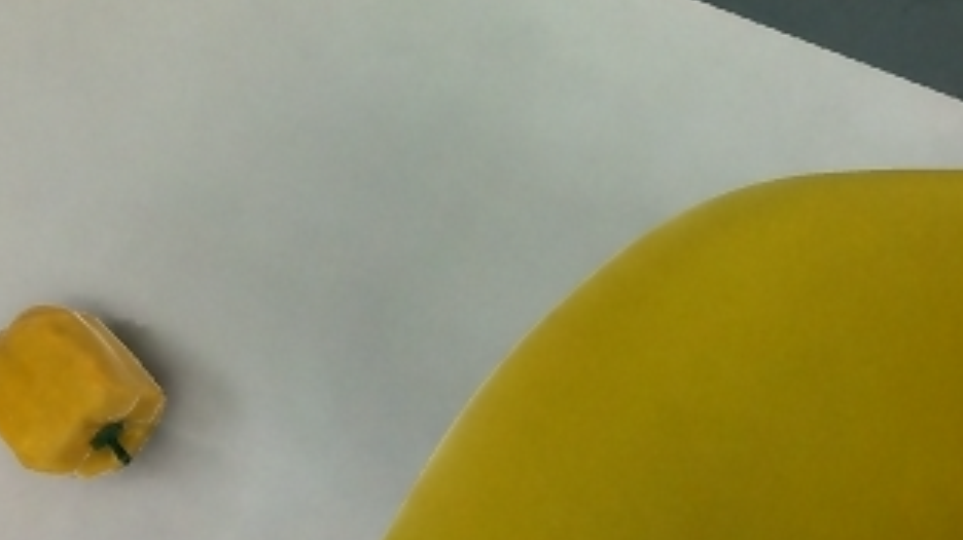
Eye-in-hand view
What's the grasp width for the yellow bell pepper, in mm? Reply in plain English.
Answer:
Somewhere near 95 millimetres.
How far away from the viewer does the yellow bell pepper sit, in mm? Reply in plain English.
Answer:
374 millimetres, roughly.
